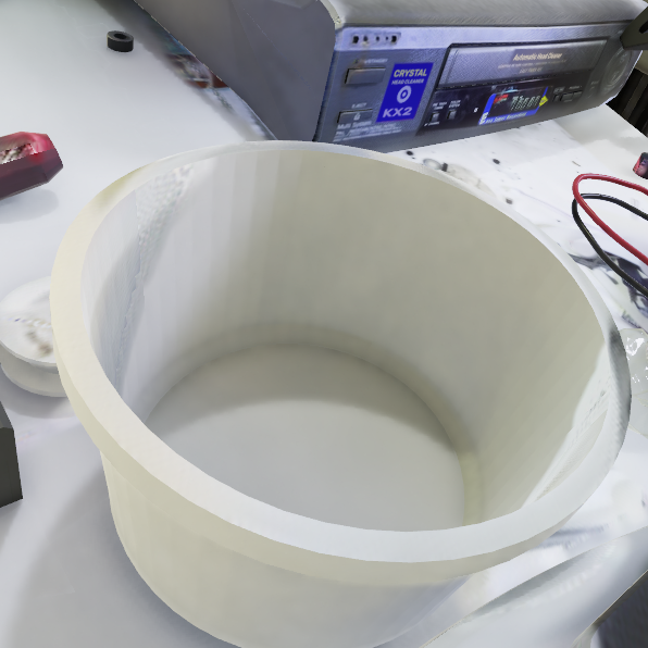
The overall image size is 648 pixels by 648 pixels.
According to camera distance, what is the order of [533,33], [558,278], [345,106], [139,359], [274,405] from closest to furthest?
[558,278], [139,359], [274,405], [345,106], [533,33]

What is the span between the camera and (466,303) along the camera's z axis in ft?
0.784

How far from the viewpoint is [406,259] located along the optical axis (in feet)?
0.806

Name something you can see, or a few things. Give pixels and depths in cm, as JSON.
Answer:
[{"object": "whitish plastic tub", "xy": [272, 303], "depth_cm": 26.1}, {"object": "large dark grey box", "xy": [423, 57], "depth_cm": 35.5}]

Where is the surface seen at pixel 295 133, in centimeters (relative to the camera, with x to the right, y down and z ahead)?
(-1.6, -10.9, 36.6)

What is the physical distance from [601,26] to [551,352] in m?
0.366

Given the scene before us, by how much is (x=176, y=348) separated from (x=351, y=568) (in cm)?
14.1

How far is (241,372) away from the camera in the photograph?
25.7 centimetres

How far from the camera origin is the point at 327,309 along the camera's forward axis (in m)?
0.267

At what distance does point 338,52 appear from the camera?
320mm

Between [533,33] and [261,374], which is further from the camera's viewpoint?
[533,33]

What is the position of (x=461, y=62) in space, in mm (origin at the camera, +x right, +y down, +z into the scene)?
(83, -159, 376)

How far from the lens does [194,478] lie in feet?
0.408

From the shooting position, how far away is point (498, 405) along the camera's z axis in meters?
0.230

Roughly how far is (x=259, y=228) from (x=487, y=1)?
0.260m

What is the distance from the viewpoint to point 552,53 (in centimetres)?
43.0

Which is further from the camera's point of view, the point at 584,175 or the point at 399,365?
the point at 584,175

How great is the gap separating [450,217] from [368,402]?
0.265 ft
